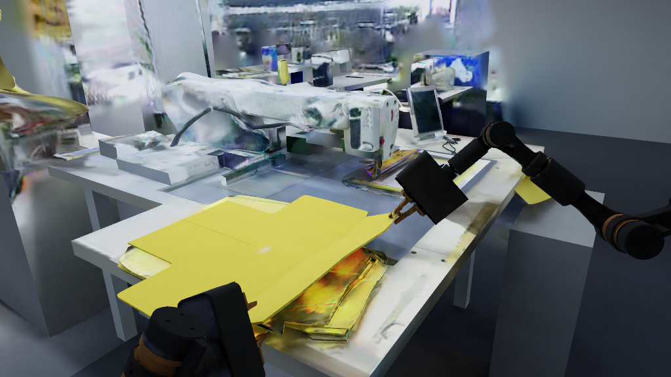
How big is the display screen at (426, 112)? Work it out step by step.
True size ≈ 22.9 cm
Opposite edges: (421, 86), (431, 138)
Size in the image = √((431 - 421)² + (138 - 86)²) = 53 px
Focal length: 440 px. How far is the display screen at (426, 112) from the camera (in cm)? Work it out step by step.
Depth = focal length · true size / size in the image = 440 · 22.9 / 53 = 190.1 cm
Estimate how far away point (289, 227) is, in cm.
109.2
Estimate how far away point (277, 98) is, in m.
1.51
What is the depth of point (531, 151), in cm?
91.4
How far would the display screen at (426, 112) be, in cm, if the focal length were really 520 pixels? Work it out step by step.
Depth = focal length · true size / size in the image = 520 · 22.9 / 53 = 224.7 cm
